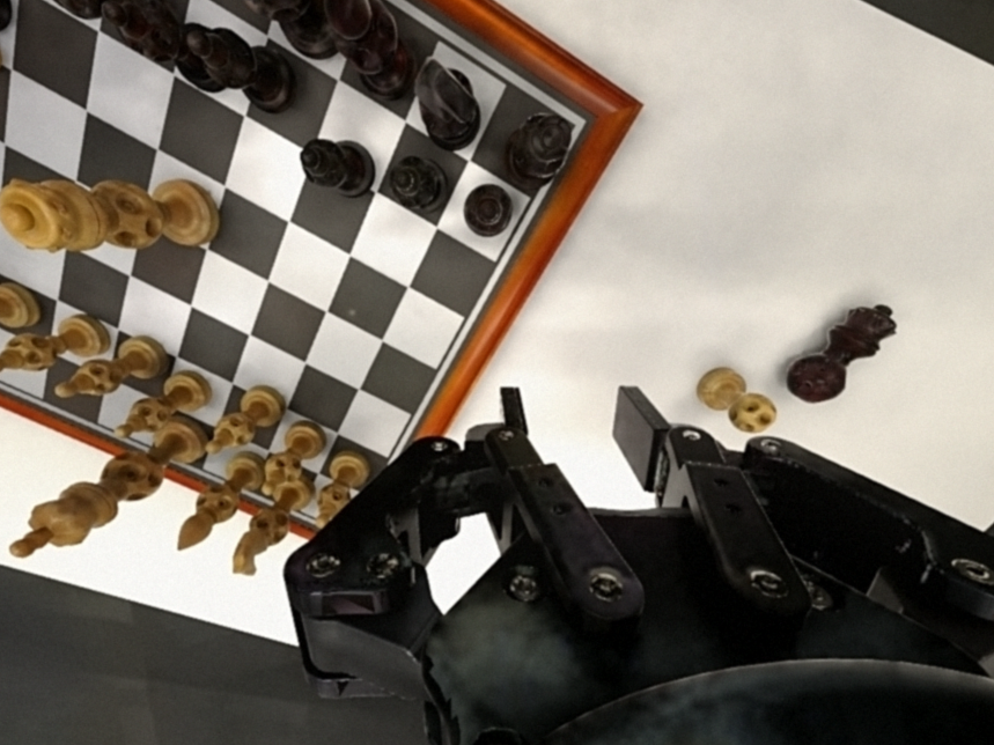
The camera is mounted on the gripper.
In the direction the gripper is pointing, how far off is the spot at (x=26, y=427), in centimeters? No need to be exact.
14 cm.
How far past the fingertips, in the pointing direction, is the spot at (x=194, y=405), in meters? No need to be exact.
0.11 m.
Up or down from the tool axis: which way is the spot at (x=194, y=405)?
Down.
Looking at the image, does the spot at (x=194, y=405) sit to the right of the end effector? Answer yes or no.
No.
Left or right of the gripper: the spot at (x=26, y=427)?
Left.
